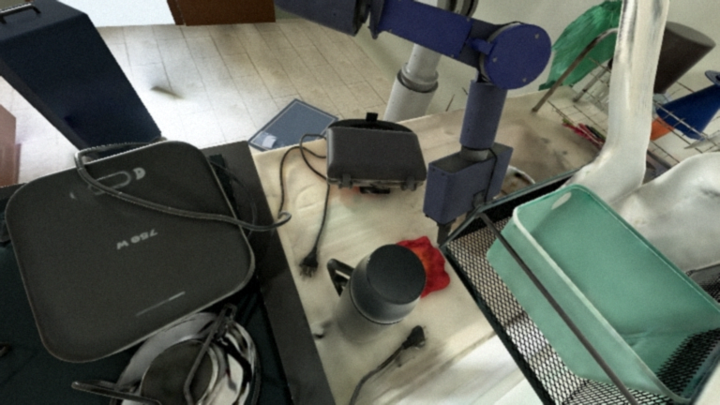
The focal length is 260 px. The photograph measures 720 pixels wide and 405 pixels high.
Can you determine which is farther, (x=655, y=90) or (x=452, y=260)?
(x=655, y=90)

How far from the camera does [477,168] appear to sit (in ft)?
1.207

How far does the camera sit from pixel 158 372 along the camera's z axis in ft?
0.939

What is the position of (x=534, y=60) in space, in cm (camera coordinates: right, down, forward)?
(16.1, -13.1, 24.1)

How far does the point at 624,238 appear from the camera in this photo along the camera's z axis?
0.200 m

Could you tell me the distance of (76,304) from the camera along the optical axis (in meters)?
0.261

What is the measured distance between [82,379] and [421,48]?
1.032 metres

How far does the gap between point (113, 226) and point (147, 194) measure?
0.046 meters

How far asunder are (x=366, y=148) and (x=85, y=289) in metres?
0.473

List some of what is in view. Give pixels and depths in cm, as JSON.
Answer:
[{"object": "white column", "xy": [637, 57], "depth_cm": 20.5}, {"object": "dark grey sandwich grill", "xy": [383, 157], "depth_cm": 56.8}, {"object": "black thermos flask", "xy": [349, 319], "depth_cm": 35.5}, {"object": "black closed appliance", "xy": [172, 264], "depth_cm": 29.4}, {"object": "black wire wall basket", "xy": [487, 214], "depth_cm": 21.0}]

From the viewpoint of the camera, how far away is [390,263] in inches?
10.77

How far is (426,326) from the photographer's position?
1.510 ft

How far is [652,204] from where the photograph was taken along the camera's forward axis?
0.760 feet

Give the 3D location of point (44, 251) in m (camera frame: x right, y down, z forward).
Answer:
(-0.323, 0.050, 0.267)

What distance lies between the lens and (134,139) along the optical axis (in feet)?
4.927

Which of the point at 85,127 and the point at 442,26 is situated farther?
the point at 85,127

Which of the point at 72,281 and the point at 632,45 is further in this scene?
the point at 72,281

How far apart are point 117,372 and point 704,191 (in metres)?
0.598
